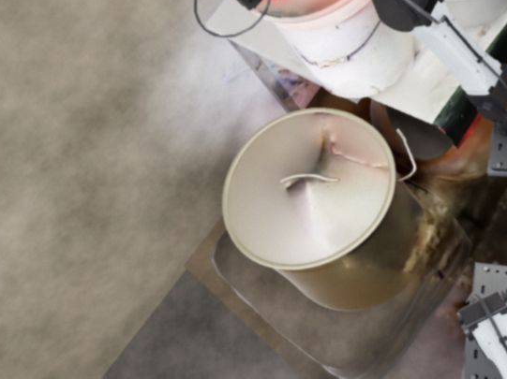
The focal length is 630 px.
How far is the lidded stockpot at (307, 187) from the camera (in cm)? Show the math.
Real size ≈ 44.6 cm
Endpoints: (231, 238), (383, 137)
Size in pixels = √((383 − 231)² + (238 − 137)²) = 182 px
Depth = focal length × real size / size in pixels = 630 × 44.6 / 182 = 154.4 cm
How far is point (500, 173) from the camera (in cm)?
117.4
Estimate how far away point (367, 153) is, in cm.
149.7
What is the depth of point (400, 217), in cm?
154.7
